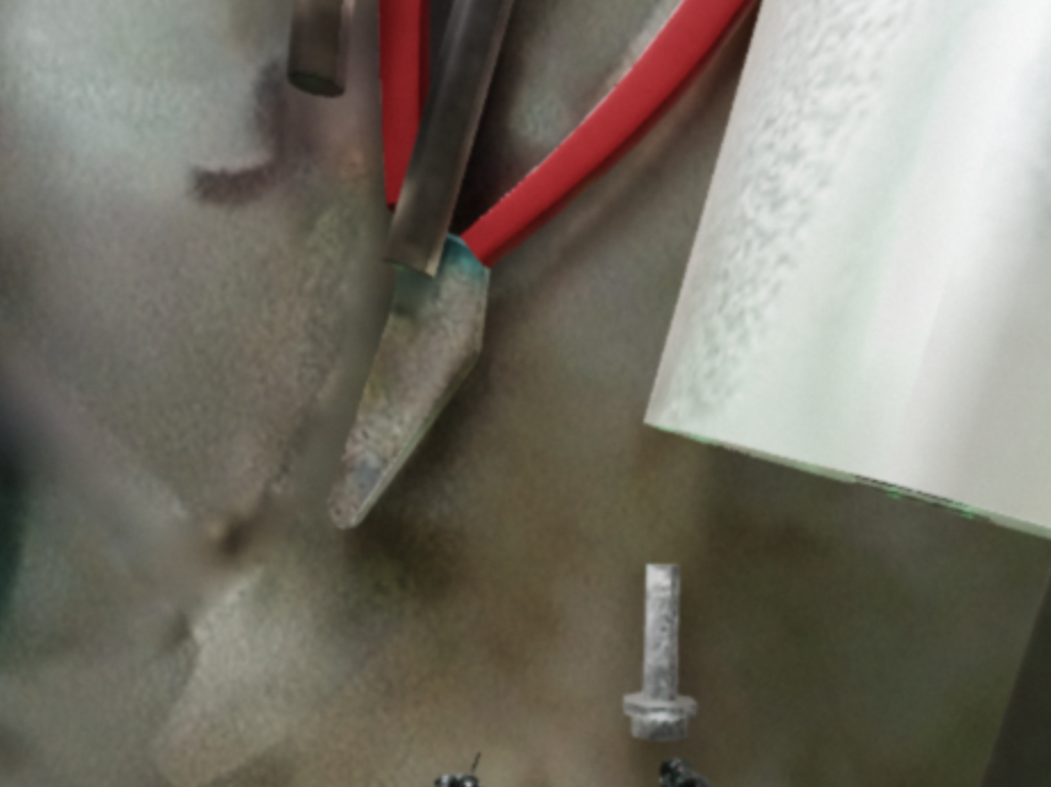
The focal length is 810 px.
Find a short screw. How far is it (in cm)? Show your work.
Pixel: (660, 638)
Endpoints: (659, 564), (659, 741)
Size in pixels = 741 - 564 = 177 px
Real size ≈ 2.9 cm
Distance from the camera = focal length · real size / size in pixels = 810 · 2.9 / 177 = 13.3 cm
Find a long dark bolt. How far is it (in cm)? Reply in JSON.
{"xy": [440, 139], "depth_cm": 12.3}
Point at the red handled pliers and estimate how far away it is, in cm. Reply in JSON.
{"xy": [421, 369], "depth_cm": 13.3}
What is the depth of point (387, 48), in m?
0.129
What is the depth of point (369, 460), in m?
0.134
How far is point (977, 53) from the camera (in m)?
0.061
